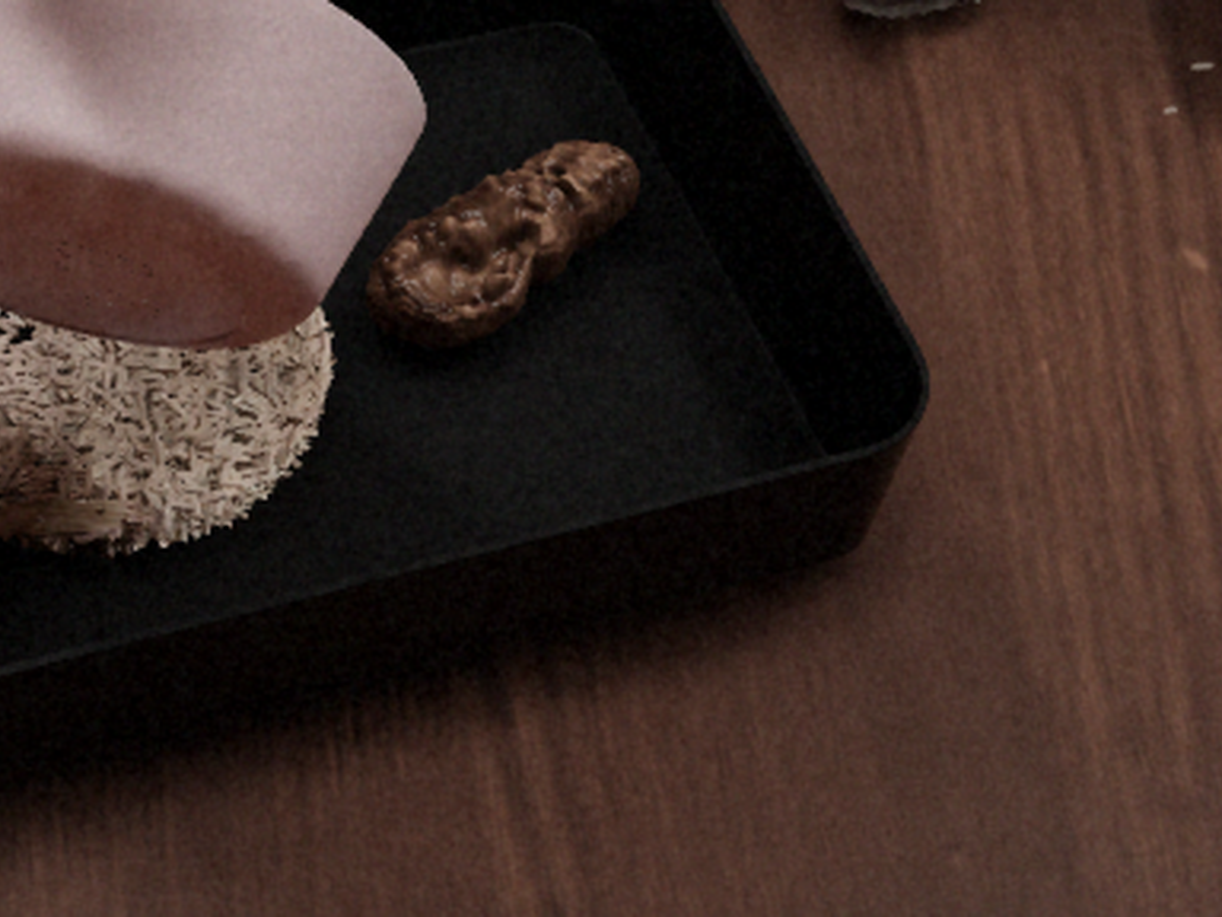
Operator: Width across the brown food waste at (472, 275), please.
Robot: Approx. 2.5 cm.
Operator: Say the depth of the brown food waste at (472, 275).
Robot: Approx. 108.6 cm.
